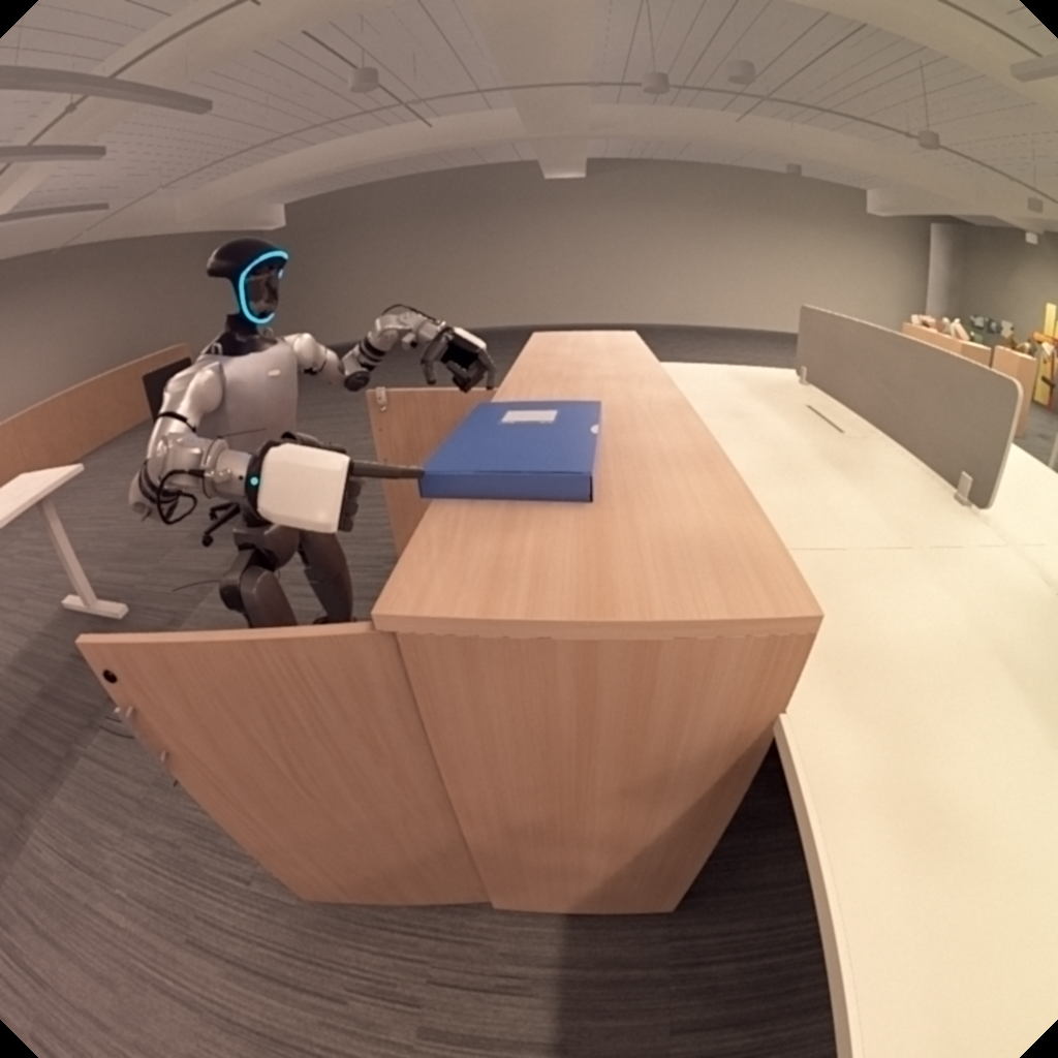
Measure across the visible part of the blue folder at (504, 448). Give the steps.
Actual size ≈ 22.6 cm
Edge pixels: (438, 447), (599, 451)
Apparent size = sqrt((599 - 438)^2 + (451 - 447)^2) = 161 px
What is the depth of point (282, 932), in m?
0.782
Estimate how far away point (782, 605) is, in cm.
40.9
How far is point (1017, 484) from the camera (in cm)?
89.7
